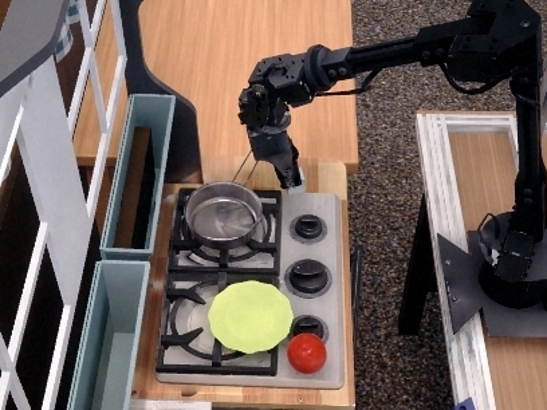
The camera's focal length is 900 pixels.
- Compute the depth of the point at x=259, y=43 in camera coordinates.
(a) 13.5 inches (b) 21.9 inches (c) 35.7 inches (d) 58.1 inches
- (d) 58.1 inches
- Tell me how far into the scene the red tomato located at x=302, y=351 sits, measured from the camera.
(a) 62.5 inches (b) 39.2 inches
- (b) 39.2 inches
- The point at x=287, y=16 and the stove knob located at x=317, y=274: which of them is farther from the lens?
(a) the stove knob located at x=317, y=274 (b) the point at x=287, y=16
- (b) the point at x=287, y=16
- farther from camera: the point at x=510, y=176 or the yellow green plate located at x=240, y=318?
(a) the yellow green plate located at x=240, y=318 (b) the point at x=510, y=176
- (b) the point at x=510, y=176
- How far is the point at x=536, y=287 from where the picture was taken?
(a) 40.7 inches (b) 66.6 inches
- (a) 40.7 inches
